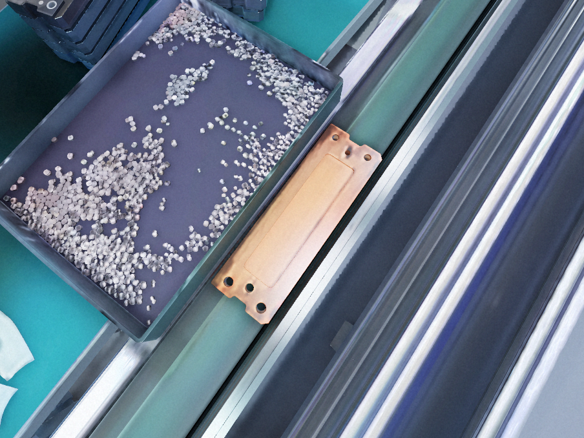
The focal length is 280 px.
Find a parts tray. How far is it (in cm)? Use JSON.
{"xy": [124, 88], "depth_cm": 26.6}
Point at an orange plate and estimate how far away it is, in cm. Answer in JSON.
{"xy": [349, 168], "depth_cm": 23.8}
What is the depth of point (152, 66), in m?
0.271
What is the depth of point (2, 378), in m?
0.217
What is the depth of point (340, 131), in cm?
24.5
